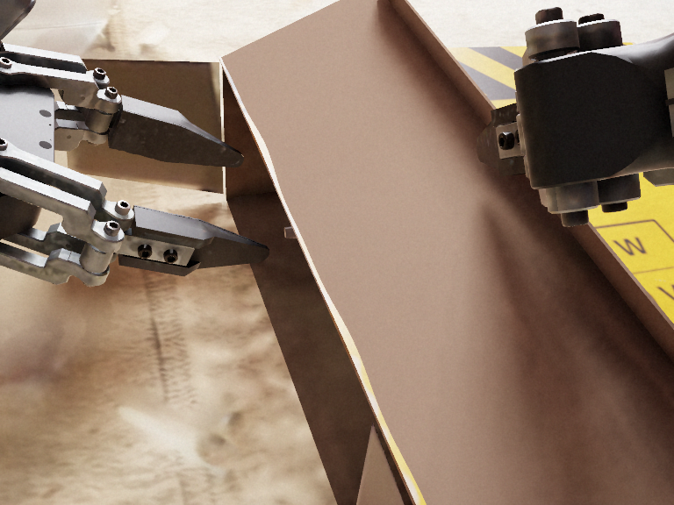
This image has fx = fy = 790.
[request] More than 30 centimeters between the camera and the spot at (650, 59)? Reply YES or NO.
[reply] NO
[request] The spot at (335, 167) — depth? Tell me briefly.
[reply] Looks like 30.7 centimeters.
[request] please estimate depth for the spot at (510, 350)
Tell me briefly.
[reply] Somewhere near 23.7 centimeters.
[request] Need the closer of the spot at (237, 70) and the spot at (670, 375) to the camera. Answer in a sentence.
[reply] Pretty sure it's the spot at (670, 375).
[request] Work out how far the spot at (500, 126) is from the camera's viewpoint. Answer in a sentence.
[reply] It's roughly 23.5 centimeters from the lens.
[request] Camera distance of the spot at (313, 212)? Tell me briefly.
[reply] Estimated at 29.6 centimeters.
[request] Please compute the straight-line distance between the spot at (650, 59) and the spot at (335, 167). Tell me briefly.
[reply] Approximately 17.4 centimeters.
